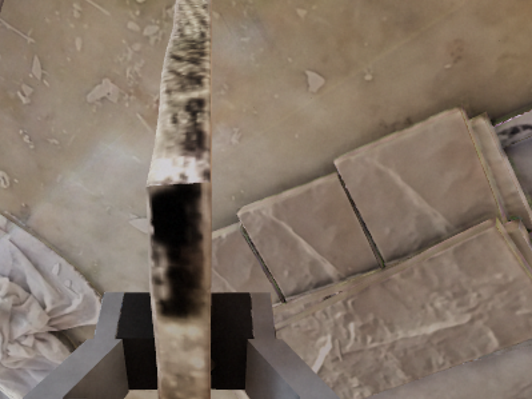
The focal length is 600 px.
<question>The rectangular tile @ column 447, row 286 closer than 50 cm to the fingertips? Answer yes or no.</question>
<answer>yes</answer>
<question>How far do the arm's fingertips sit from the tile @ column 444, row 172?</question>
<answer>35.6 cm</answer>
